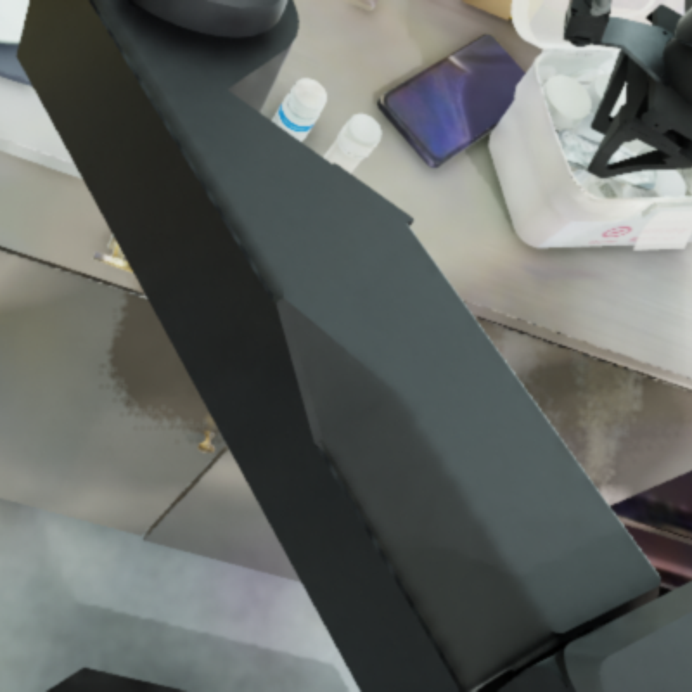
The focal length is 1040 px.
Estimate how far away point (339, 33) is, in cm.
86.6
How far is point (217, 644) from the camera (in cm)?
161.2
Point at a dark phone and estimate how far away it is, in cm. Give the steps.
Location: (417, 111)
Opposite edges: (434, 64), (483, 136)
Size in pixels = sqrt((483 - 434)^2 + (136 - 64)^2) = 87 px
Real size: about 7.6 cm
Depth = focal length * real size / size in pixels = 1040 * 7.6 / 87 = 90.9 cm
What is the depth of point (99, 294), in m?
0.896
